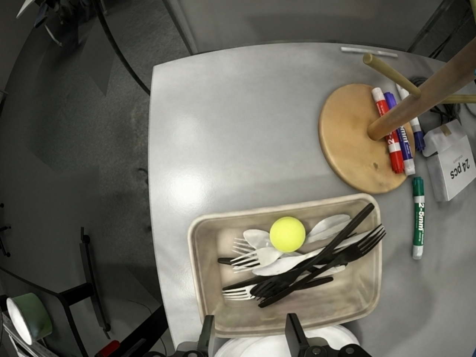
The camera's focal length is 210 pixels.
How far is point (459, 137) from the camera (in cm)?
19.9
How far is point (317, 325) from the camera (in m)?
0.186
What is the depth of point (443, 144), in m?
0.205
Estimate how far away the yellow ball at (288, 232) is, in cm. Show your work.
Actual span ≈ 3.8 cm
Edge pixels: (274, 247), (300, 222)
Span in pixels = √((300 - 274)² + (247 - 222)²) = 36 px
Distance = focal length · actual span / span in pixels = 210 · 3.8 / 36 = 22.2 cm
